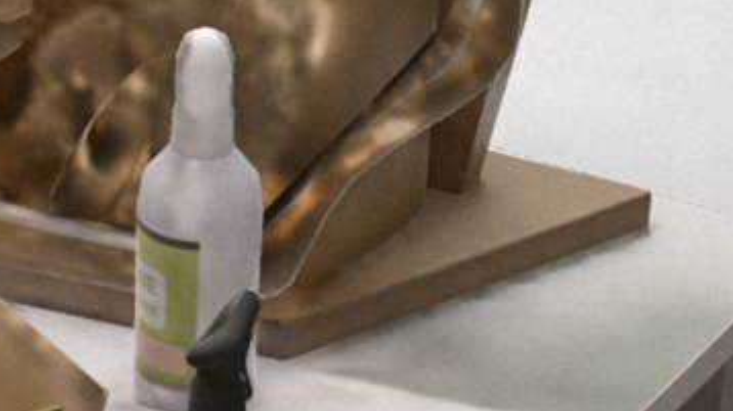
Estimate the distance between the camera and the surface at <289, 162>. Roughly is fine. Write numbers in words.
Two hundred sixty-four centimetres.

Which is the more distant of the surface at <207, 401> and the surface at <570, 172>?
The surface at <570, 172>.

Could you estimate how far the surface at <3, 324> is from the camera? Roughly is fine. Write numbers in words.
Two hundred twelve centimetres.

